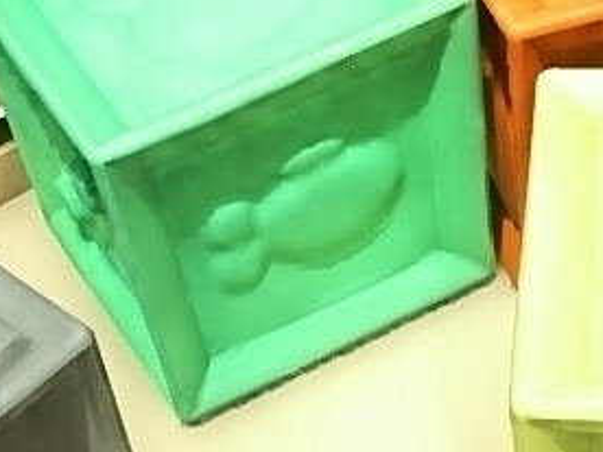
[request] Distance of the green block near column 232, row 112 from the lens? (Unit: m) A rough figure will do. Tell me briefly.
[reply] The depth is 0.19m.
[request] Estimate the distance between the camera and the spot at column 527, row 103. (Unit: m) A rough figure will do. Tell me briefly.
[reply] It's 0.20m away.
[request] From the camera, how far is the spot at column 571, row 348? (Unit: m) A rough figure will do. Tell me briefly.
[reply] I'd say 0.16m.
[request] What's the camera's distance to the spot at column 398, row 350? (Unit: m) A rough figure will do. Tell me briefly.
[reply] About 0.23m.
[request] depth from camera for the spot at column 77, row 359
(Unit: m) A rough figure will do. Tell me briefly.
[reply] Its depth is about 0.17m.
